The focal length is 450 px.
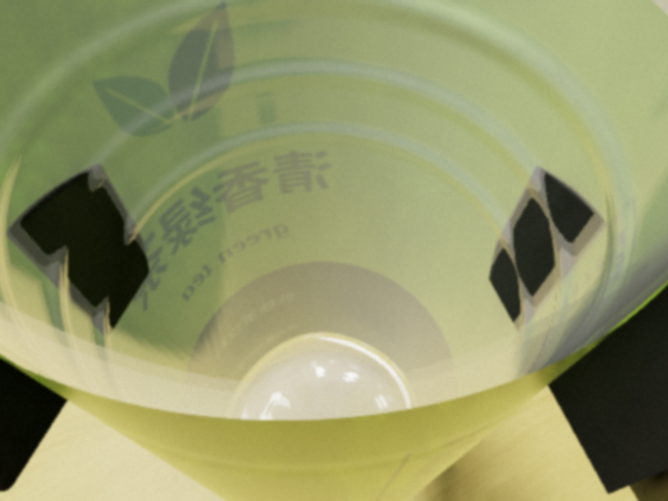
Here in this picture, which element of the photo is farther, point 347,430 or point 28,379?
point 28,379

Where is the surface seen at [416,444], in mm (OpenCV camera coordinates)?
(5, 12, 27)

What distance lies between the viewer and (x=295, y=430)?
21mm

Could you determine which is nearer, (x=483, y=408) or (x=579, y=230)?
(x=483, y=408)

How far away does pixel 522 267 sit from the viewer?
0.217 feet

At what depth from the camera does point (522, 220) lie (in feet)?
0.22

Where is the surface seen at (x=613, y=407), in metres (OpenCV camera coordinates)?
(0.028, 0.016, 0.045)

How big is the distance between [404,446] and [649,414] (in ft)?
0.09

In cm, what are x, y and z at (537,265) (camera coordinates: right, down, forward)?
(2.8, 0.2, 6.1)

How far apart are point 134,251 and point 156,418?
0.06 m

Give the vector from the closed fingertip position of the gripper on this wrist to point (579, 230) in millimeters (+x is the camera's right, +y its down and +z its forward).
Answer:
(31, 4, -24)

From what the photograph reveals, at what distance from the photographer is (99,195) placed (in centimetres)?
6.3

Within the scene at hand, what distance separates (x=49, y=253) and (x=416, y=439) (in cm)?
4.6

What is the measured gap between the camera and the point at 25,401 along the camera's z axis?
0.156 ft

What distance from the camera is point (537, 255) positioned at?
61mm

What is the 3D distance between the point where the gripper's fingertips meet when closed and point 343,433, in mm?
56

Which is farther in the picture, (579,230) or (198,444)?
(579,230)

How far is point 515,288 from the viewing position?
69 millimetres

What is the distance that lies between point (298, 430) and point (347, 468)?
0.038 feet

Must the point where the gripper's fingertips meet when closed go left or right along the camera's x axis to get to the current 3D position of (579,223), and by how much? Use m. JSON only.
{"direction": "right", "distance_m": 0.031}

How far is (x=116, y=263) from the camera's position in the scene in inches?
2.66

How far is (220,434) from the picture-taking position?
0.072 feet

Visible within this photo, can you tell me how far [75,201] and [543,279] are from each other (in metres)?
0.06
